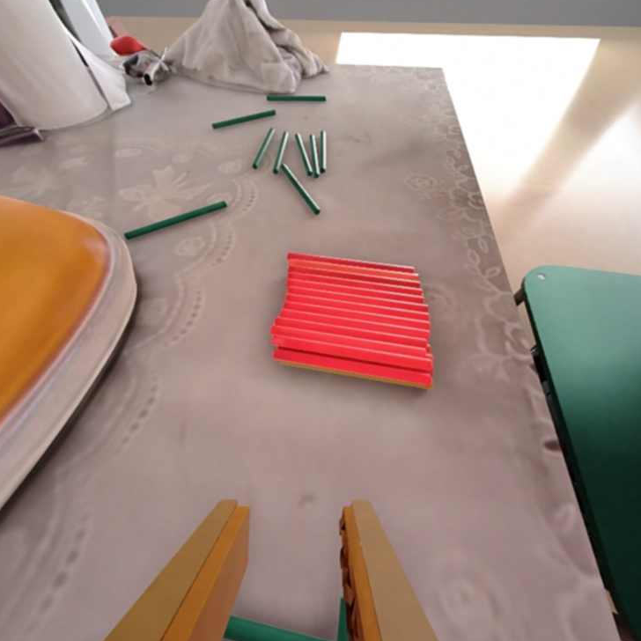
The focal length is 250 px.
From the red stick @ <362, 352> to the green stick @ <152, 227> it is 6.9 in.
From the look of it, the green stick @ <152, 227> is 7.2 in from the camera.
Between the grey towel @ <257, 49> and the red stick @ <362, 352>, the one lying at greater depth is the grey towel.
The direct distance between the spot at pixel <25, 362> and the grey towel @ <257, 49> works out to 16.6 in.
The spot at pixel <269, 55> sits 12.5 in from the camera.
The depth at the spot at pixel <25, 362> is 3.9 in.
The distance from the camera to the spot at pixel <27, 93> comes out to 10.1 in.
